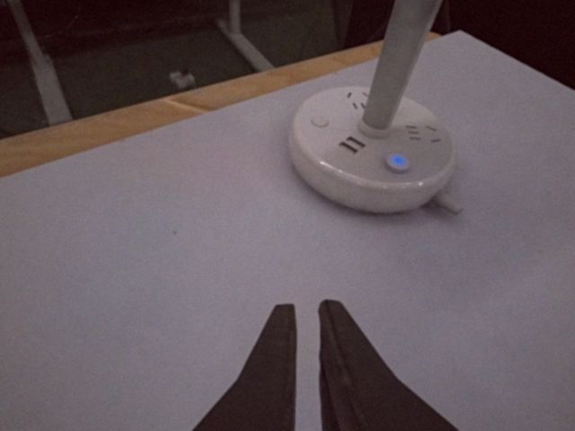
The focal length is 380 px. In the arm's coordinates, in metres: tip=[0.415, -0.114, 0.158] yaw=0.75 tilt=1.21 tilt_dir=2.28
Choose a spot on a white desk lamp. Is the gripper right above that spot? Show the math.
White desk lamp: pixel (354, 154)
Going straight down, the gripper lands at: (279, 414)
Offset right in the picture ≈ 0.045 m
Offset up in the picture ≈ 0.147 m
Picture right, in the arm's axes = (cos(yaw), sin(yaw)) = (cos(0.75), sin(0.75)) = (0.732, 0.682)
Picture up, in the arm's axes = (-sin(yaw), cos(yaw)) = (-0.682, 0.732)
Move = offset right · picture right + offset up · picture up = 0.045 · (0.732, 0.682) + 0.147 · (-0.682, 0.732) = (-0.067, 0.138) m
Target = tip + move = (0.415, -0.114) + (-0.067, 0.138) = (0.348, 0.024) m
Distance to move = √((-0.067)² + 0.138²) = 0.153 m
Lined up (within 0.02 m)? 0.153 ≥ 0.02, so no
